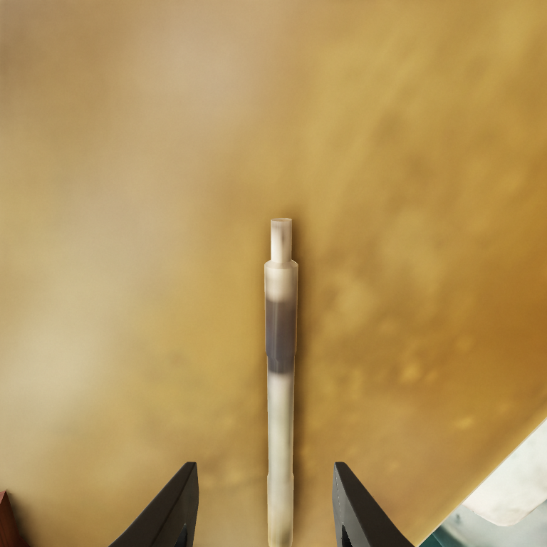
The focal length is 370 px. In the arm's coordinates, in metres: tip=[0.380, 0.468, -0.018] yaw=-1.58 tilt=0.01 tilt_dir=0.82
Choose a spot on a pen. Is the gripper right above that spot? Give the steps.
Pen: pixel (278, 533)
Spot straight below the gripper: (267, 417)
Error right in the image ≈ 0.004 m
Error up in the image ≈ -0.043 m
Image right, in the arm's axes = (cos(yaw), sin(yaw)) = (cos(-1.58), sin(-1.58)) = (-0.009, -1.000)
Image up, in the arm's axes = (-sin(yaw), cos(yaw)) = (1.000, -0.009)
Move = error right · image right + error up · image up = 0.004 · (-0.009, -1.000) + (-0.043) · (1.000, -0.009) = (-0.043, -0.004) m
Target = tip + move = (0.380, 0.468) + (-0.043, -0.004) = (0.337, 0.464) m
Length of the move = √((-0.043)² + (-0.004)²) = 0.043 m
Lined up (within 0.02 m)? 0.043 ≥ 0.02, so no
